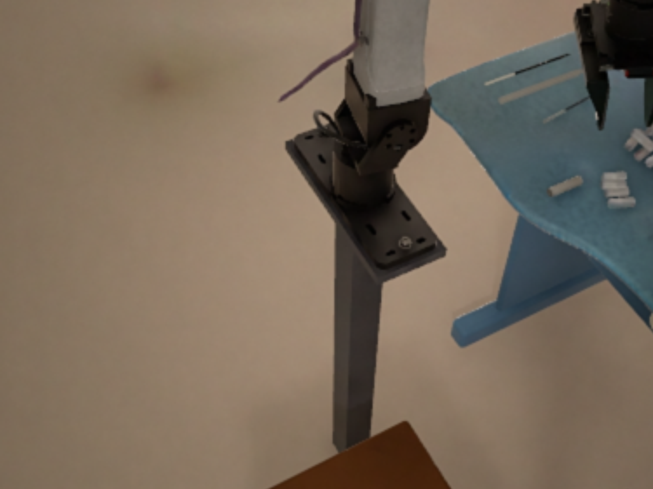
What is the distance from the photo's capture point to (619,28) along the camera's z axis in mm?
858

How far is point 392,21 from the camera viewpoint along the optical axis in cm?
75.2

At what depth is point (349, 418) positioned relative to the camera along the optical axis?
1283mm

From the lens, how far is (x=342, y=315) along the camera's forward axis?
1.110 metres

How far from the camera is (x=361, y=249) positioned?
2.951ft

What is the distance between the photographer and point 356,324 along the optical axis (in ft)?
3.603

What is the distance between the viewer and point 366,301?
1071 mm

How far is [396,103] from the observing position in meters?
0.815

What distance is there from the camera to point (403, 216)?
91.3cm
